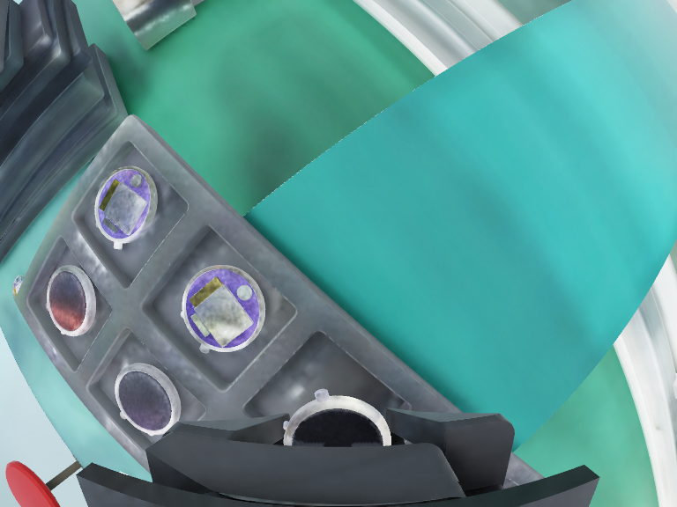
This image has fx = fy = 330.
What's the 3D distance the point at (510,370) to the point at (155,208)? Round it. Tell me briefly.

My estimate is 9 in.

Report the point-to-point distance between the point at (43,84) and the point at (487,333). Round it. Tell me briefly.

It comes to 17 in.

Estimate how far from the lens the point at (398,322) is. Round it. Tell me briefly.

Roughly 7 in from the viewpoint.

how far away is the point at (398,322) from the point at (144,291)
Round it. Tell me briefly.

The distance is about 6 in.

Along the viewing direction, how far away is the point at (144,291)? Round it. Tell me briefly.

6 in from the camera.

